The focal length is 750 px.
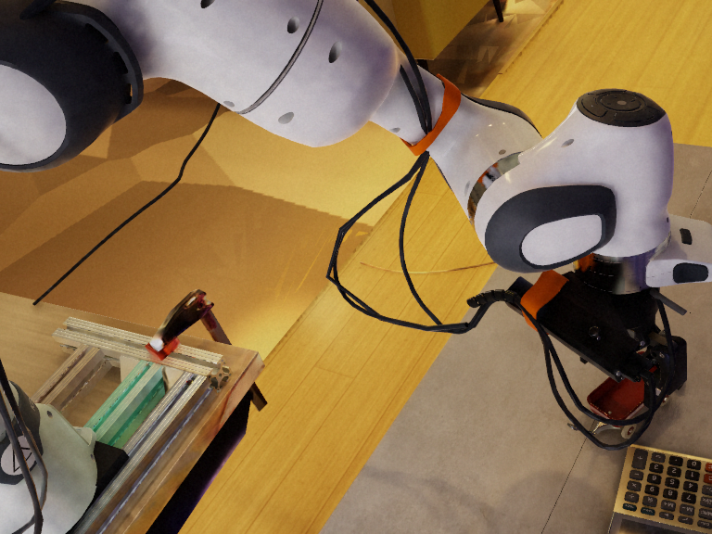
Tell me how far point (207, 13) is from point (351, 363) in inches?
65.87

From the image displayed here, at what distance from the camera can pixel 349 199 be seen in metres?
2.658

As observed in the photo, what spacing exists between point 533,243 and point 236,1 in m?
0.297

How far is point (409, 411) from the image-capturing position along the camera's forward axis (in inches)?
36.45

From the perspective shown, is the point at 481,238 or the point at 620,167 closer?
the point at 620,167

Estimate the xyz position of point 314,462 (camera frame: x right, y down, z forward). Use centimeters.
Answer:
(-10.1, 47.9, 184.8)

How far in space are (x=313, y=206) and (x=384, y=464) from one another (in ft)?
6.138

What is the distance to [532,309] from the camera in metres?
0.680

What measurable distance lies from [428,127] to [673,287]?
0.493 m

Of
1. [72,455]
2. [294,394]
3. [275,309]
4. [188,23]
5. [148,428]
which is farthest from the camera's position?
[275,309]

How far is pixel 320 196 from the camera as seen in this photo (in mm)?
2722

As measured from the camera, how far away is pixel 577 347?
65.0 cm

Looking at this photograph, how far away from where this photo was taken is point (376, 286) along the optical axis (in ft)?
7.481

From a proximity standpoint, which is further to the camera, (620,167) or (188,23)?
(620,167)

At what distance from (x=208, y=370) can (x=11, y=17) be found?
611mm

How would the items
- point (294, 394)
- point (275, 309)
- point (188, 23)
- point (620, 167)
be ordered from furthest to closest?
point (275, 309), point (294, 394), point (620, 167), point (188, 23)

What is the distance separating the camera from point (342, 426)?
1.908 meters

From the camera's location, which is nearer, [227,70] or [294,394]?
[227,70]

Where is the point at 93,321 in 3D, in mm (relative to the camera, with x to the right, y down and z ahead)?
(-398, 82, 1162)

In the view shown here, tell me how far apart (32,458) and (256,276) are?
5.540 feet

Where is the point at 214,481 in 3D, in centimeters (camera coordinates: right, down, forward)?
(-35.0, 53.3, 188.3)

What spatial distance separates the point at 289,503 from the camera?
5.826ft

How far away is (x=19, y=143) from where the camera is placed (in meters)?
0.431
